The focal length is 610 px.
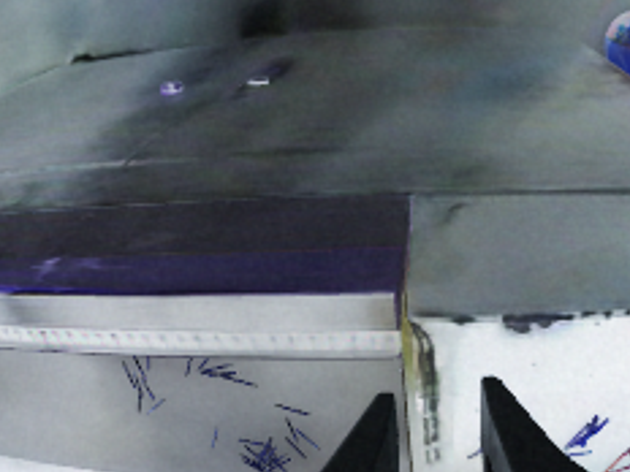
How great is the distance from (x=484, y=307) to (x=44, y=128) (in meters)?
0.581

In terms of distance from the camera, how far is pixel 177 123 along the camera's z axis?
1.902 ft

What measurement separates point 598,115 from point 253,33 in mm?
740

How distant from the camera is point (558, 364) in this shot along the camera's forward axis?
25.3cm

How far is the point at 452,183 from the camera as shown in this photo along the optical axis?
14.68 inches

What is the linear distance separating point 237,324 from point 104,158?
0.281 m

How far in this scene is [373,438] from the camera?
87 millimetres

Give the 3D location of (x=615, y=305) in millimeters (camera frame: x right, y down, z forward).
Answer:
(129, 30, 238)

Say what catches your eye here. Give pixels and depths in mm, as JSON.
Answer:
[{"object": "ruler rail", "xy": [175, 324], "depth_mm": 303}]

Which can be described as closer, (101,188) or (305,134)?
(101,188)

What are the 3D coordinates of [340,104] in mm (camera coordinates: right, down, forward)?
(23, -125, 571)

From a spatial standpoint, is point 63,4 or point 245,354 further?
point 63,4

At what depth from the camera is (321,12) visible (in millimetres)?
1028

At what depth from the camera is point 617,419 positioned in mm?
263

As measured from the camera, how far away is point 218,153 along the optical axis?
478 millimetres

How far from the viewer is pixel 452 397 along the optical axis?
27.0cm

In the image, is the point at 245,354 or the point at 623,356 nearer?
the point at 623,356

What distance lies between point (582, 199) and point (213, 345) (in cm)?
22.6
